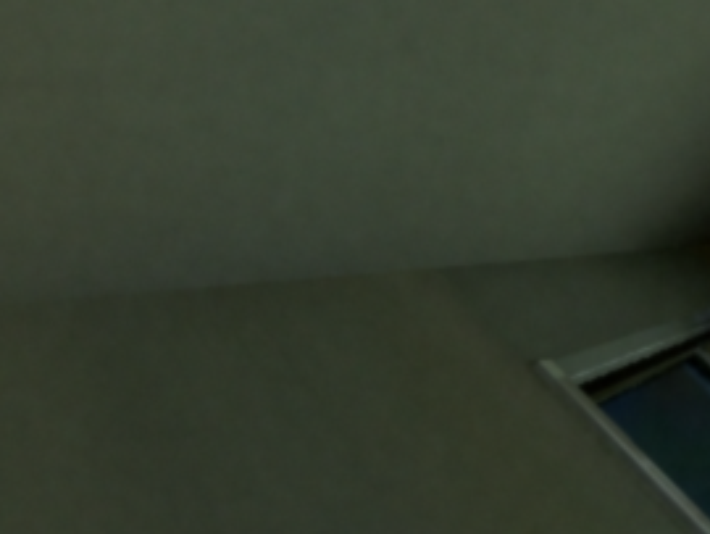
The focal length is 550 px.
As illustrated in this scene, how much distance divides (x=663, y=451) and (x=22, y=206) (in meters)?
1.315

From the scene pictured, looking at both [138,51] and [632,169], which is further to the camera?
[632,169]

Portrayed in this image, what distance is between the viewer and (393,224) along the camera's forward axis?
1241mm

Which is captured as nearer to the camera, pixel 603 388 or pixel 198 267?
pixel 198 267

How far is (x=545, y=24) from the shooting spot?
43.25 inches

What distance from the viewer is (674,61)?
4.629ft

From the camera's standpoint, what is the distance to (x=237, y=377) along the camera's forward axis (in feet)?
3.031

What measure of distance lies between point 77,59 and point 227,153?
0.743 feet

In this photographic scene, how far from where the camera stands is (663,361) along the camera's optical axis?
1.450m

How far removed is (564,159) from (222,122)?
3.001ft

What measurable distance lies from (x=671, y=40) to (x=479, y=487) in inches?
48.47

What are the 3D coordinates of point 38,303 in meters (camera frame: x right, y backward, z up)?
(-0.449, -0.938, -0.062)

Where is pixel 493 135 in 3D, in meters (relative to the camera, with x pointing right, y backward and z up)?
(0.316, -1.224, 0.290)

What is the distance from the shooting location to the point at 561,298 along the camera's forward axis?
5.021ft

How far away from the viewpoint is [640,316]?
1614 millimetres

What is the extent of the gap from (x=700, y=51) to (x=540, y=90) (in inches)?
25.25

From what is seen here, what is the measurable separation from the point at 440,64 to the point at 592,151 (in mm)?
673

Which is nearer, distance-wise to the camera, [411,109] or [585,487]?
[585,487]

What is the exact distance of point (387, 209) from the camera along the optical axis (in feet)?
3.941

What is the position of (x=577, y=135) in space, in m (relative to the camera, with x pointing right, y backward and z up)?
(0.586, -1.390, 0.343)

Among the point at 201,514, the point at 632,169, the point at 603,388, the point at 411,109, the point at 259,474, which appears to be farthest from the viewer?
the point at 632,169

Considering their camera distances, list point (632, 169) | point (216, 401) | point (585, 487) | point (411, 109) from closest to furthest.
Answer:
point (216, 401) < point (585, 487) < point (411, 109) < point (632, 169)

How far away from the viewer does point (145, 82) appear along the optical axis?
2.692ft
